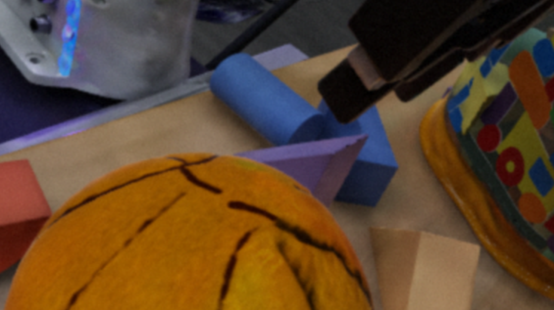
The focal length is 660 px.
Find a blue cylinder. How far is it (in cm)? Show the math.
Pixel: (282, 122)
Endpoints: (249, 124), (283, 81)
Size in pixels = √((283 − 249)² + (124 − 81)²) = 55 px
Physical size ≈ 3.7 cm
Distance = focal length × physical size ÷ size in pixels = 660 × 3.7 ÷ 55 = 44.4 cm
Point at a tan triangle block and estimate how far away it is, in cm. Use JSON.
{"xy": [412, 287], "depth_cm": 34.4}
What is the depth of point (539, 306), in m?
0.43
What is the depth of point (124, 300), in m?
0.20
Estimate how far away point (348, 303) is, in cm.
22.8
